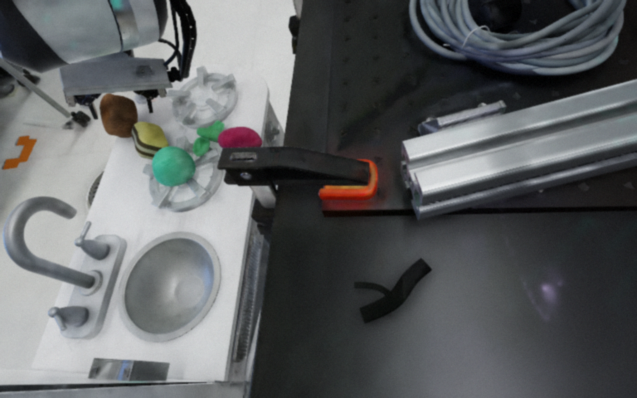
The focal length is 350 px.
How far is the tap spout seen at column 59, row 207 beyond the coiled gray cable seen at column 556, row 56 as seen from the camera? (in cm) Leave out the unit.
24.6
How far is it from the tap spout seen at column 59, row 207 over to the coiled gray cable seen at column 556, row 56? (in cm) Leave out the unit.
58.2
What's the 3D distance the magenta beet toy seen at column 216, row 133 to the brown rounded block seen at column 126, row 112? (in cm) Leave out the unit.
18.2
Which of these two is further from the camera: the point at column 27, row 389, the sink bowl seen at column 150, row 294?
sink bowl seen at column 150, row 294
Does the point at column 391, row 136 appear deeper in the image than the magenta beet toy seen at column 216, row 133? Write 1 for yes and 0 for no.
0
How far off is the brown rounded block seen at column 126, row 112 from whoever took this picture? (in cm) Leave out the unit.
63.7
